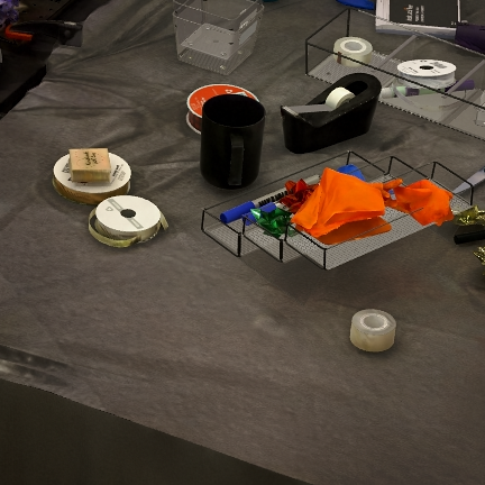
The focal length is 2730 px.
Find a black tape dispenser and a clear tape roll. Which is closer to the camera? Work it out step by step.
Black tape dispenser: at (305, 131), depth ~ 362.3 cm
Clear tape roll: at (374, 333), depth ~ 328.2 cm
Compare the depths: 328.2 < 362.3
Closer to the camera: clear tape roll
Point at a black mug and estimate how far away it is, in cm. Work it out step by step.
Position in the image: (237, 116)
Edges: (228, 189), (235, 94)
Size in pixels = sqrt((235 - 228)**2 + (189 - 94)**2) = 95 px
Real size ~ 12.6 cm
Depth = focal length * real size / size in pixels = 2730 * 12.6 / 95 = 362.1 cm
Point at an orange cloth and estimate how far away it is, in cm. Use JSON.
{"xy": [355, 204], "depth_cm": 330.9}
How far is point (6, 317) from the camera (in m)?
3.29
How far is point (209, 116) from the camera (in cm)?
356.2
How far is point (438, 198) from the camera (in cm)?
337.4
